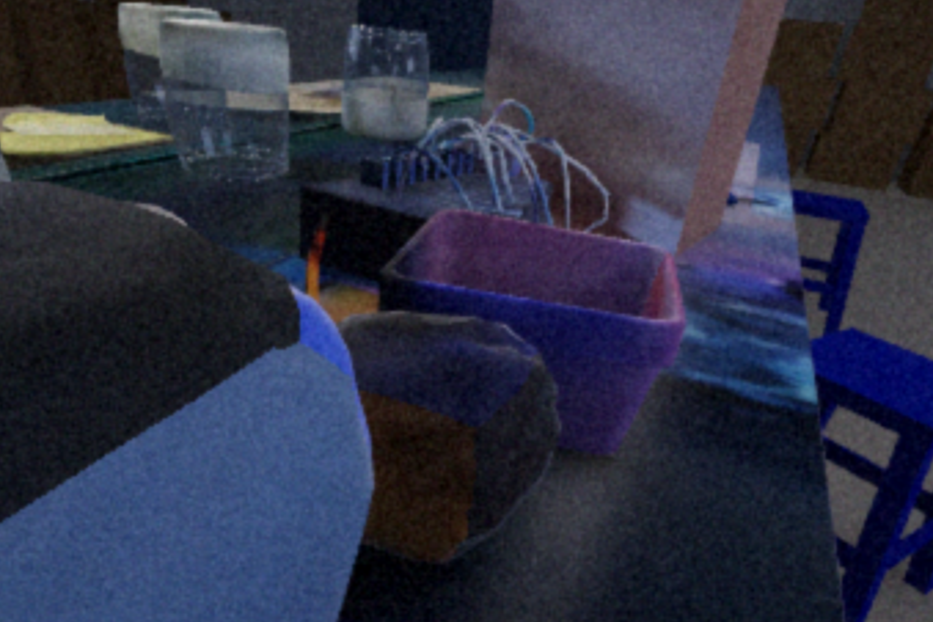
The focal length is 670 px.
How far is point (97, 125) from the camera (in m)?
1.04
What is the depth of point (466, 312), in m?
0.36
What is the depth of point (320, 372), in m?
0.15
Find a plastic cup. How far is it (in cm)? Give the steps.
Location: (216, 67)
Opposite edges: (165, 99), (288, 99)
Apparent span = 288 - 165 = 123 px
Real span ≈ 15.5 cm
Depth = focal length · real span / apparent span = 670 · 15.5 / 123 = 84.4 cm
